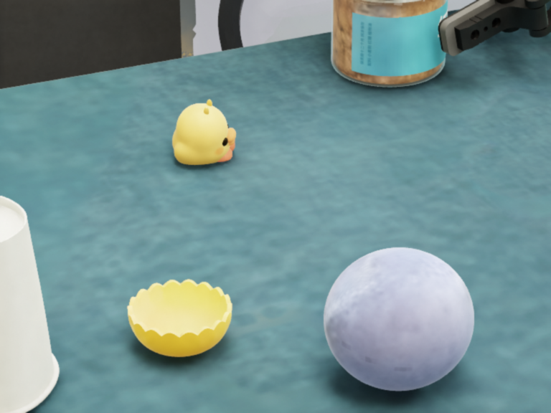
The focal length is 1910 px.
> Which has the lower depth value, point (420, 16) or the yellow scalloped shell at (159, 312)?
the yellow scalloped shell at (159, 312)
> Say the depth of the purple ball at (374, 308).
about 31.4 inches
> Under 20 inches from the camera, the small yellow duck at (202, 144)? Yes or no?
no
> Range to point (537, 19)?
about 42.8 inches
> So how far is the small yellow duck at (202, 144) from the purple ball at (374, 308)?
about 9.5 inches
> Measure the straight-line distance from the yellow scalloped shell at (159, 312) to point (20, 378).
about 3.5 inches
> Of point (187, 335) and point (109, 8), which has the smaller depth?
point (187, 335)
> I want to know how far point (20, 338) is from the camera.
about 31.8 inches
